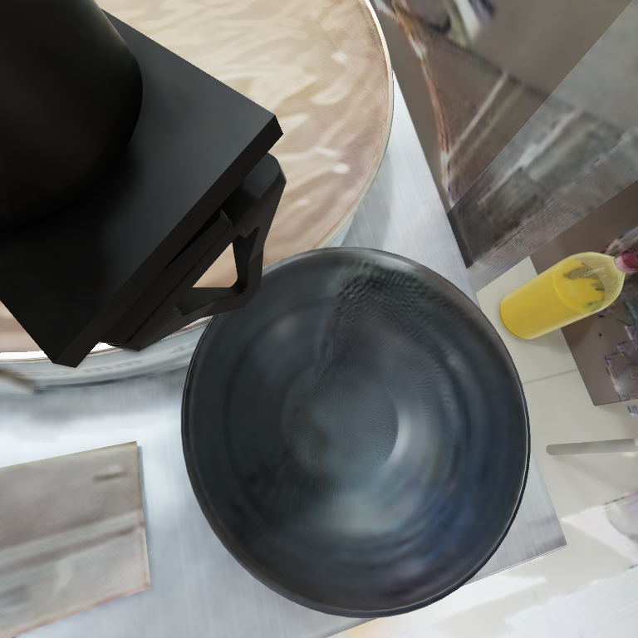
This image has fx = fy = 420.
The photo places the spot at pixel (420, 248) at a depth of 38.3 cm.
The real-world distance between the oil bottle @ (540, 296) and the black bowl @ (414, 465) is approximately 107.9 cm.
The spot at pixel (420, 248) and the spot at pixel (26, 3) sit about 34.5 cm from each other.
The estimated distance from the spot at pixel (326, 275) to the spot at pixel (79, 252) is 17.1 cm.
